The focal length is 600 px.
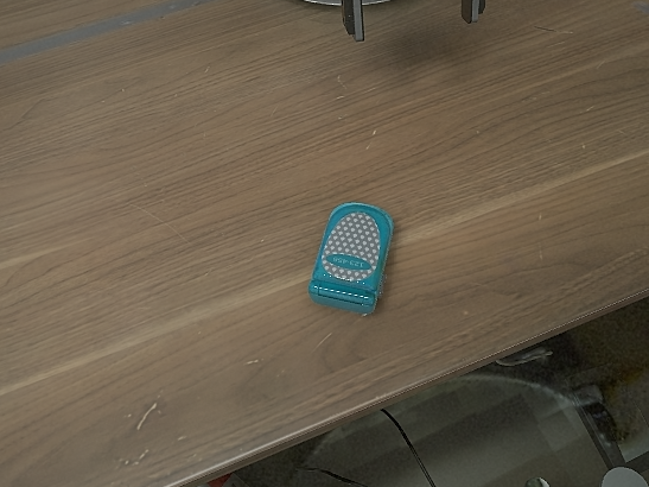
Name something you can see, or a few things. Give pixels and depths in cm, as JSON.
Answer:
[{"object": "teal rounded box", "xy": [362, 283], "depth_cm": 44.3}]

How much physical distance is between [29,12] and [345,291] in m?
0.481

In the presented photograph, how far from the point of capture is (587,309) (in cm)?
46.0

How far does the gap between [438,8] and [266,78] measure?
0.200 meters

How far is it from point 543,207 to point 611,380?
0.931 metres

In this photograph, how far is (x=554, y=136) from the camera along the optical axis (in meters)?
0.542

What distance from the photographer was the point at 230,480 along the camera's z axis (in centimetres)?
109.3

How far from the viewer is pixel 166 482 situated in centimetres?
41.0

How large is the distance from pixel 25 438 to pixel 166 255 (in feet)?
0.543

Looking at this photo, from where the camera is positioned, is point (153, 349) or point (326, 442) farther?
point (326, 442)

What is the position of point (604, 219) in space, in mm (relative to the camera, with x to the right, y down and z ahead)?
(232, -20, 498)

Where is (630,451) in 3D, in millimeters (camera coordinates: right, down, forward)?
(610, 415, 1200)

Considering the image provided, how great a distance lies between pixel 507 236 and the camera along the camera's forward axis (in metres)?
0.493

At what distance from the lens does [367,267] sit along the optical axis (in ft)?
1.471

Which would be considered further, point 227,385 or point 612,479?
point 612,479

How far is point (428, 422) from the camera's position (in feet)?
4.174

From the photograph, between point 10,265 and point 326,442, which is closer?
point 10,265

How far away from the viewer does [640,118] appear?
54.9cm
